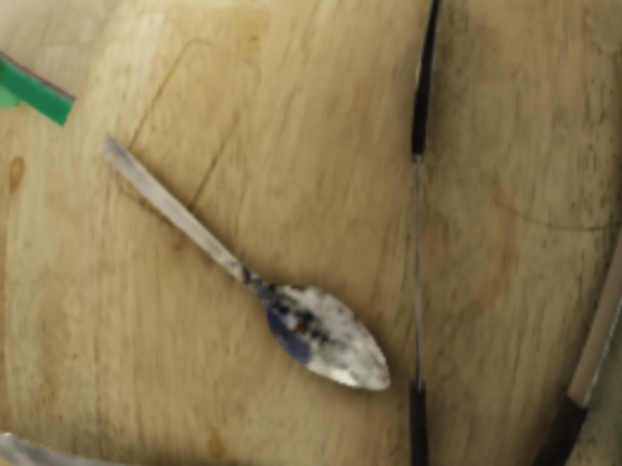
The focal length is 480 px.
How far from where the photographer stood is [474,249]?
16.3cm

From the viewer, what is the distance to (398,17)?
0.17 meters

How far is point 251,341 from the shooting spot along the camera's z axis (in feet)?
0.59

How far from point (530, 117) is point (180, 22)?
5.94 inches

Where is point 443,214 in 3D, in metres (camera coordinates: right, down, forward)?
(0.047, -0.007, 0.166)

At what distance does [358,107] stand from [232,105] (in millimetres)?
50

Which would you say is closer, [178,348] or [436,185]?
[436,185]

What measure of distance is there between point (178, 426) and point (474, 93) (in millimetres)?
179

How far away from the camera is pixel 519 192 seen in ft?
0.52

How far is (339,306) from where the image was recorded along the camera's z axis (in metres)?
0.17

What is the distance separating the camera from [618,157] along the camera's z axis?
0.15 metres

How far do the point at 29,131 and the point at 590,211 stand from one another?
0.25 metres

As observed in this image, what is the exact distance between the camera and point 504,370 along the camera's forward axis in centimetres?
16.0

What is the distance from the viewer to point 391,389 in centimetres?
16.9

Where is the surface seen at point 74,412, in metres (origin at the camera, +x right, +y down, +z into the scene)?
(-0.115, 0.085, 0.200)

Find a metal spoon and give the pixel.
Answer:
(337, 348)

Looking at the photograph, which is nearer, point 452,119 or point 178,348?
point 452,119

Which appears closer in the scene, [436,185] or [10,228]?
[436,185]
